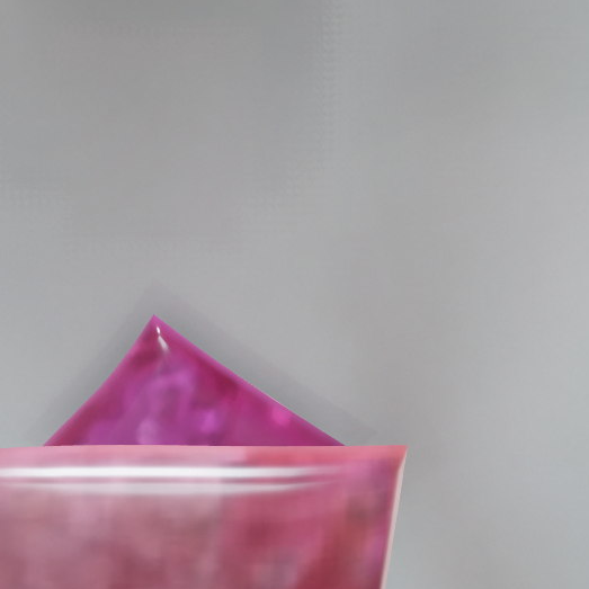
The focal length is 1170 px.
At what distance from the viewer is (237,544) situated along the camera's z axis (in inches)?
3.92

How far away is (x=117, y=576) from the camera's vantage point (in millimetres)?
99

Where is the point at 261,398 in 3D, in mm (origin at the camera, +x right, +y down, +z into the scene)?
(-5, 16, 183)

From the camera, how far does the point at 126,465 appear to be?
0.099m

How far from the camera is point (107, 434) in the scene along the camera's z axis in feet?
0.584

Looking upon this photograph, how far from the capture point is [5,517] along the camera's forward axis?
0.096 meters

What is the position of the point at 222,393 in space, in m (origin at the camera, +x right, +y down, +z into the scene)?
(-0.011, 0.015, 0.178)

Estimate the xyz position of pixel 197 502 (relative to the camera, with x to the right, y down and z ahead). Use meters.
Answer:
(-0.008, 0.018, 0.099)

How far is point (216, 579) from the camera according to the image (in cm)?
10.0

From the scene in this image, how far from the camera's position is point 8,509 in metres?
0.096

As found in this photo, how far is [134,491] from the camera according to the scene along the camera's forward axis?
3.85 inches

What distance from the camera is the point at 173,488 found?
9.8cm
